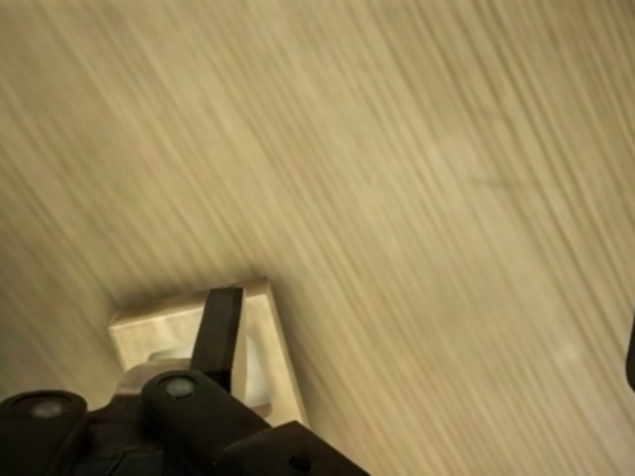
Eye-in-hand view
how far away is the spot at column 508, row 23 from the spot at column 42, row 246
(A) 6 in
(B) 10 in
(A)
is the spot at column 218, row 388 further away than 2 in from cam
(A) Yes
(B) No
(A)
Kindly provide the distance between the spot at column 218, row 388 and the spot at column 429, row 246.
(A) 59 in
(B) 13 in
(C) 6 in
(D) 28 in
(C)
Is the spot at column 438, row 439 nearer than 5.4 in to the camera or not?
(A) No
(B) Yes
(A)
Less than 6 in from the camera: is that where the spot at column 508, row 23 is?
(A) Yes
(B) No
(B)
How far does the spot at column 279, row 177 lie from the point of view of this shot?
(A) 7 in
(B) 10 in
(B)
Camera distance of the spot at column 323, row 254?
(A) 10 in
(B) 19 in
(A)
